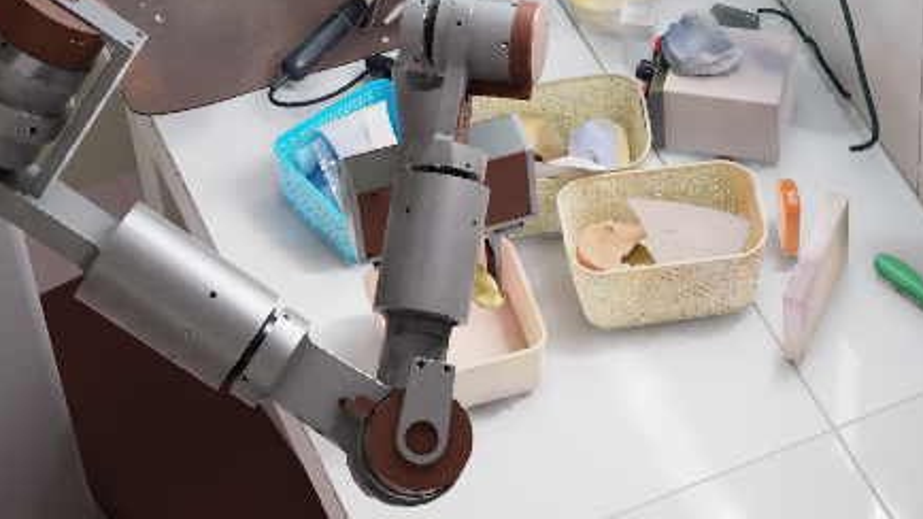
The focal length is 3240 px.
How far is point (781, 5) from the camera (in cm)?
307.1
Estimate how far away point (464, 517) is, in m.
2.66
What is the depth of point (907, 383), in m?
2.74
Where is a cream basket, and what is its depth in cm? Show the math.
Location: (666, 292)
Opposite edges: (567, 256), (767, 229)
Apparent span = √((767 - 567)² + (256 - 229)²) = 202 px
Real span ≈ 18.1 cm
Distance = focal length × real span / apparent span = 3240 × 18.1 / 202 = 290.3 cm
